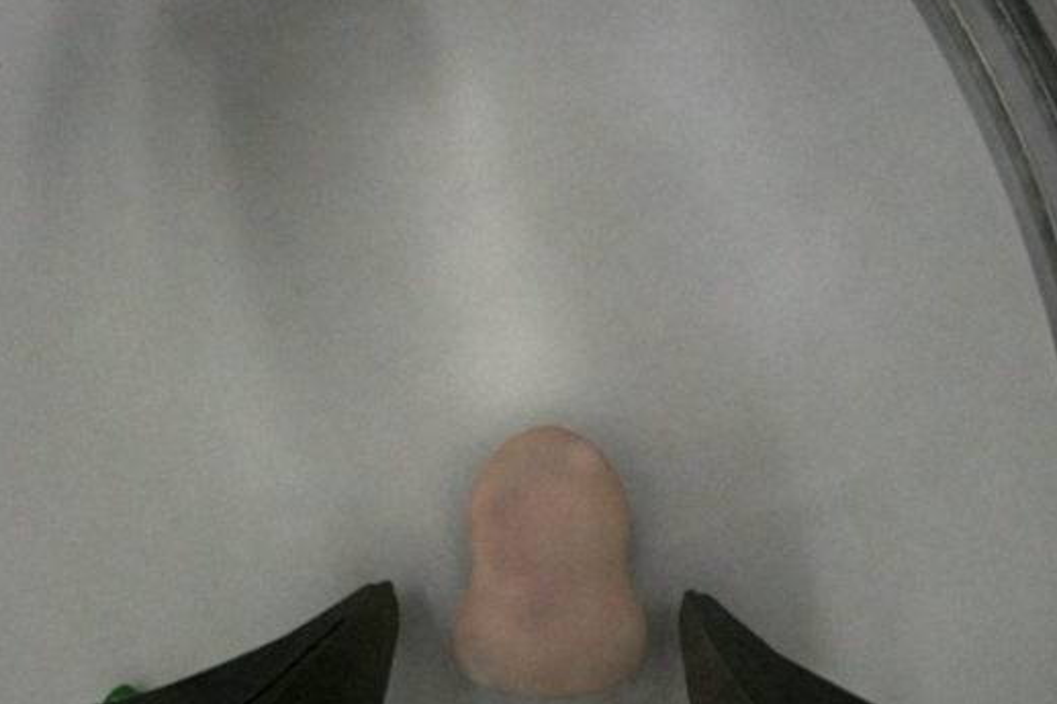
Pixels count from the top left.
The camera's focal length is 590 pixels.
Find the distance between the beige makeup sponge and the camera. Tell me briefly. Roughly 100 millimetres.
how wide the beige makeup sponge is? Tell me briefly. 30 millimetres wide.
